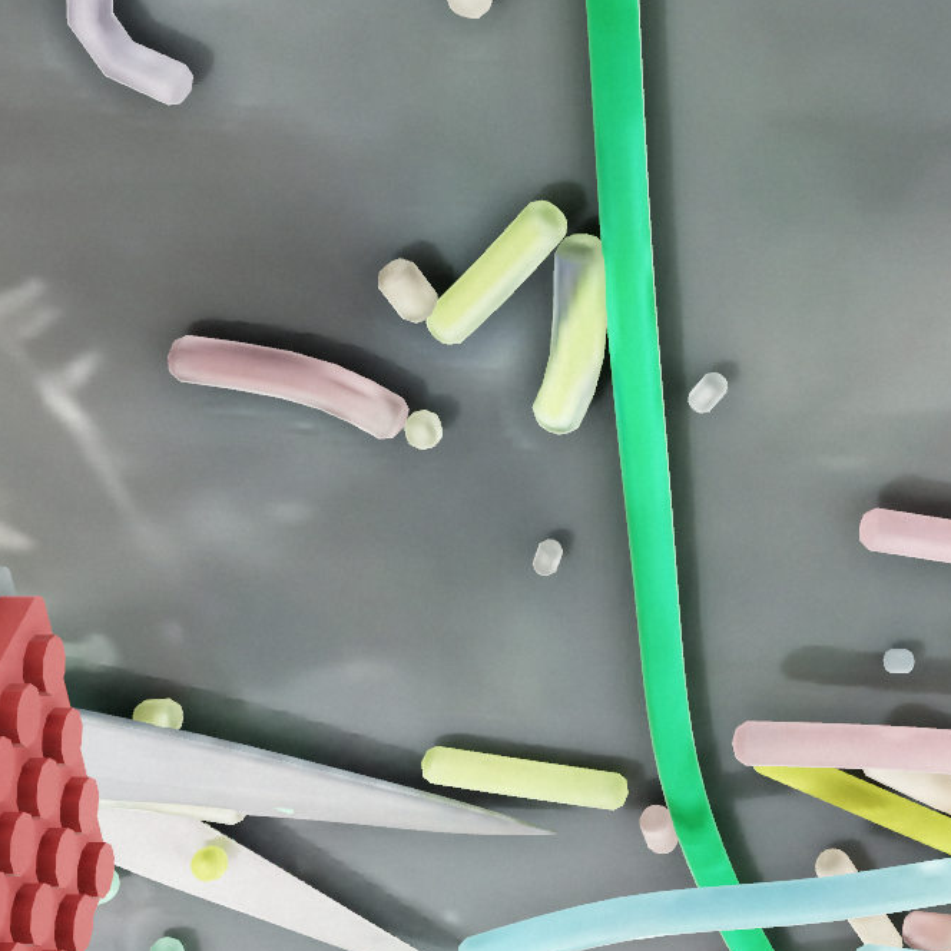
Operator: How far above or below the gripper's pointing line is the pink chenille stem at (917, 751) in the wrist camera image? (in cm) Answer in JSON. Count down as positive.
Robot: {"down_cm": 12.1}
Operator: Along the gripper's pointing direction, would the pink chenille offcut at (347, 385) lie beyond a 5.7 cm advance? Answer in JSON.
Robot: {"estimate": true}
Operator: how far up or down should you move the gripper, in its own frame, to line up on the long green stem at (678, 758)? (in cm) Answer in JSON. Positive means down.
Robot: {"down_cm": 13.0}
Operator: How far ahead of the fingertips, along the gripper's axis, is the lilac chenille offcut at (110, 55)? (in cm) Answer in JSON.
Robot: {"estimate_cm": 13.5}
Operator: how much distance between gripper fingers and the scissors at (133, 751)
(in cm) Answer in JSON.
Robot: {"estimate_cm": 20.3}
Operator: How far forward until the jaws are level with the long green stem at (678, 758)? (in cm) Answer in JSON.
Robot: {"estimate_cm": 13.4}
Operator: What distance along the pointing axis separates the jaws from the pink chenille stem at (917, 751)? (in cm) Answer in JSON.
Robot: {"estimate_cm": 12.6}
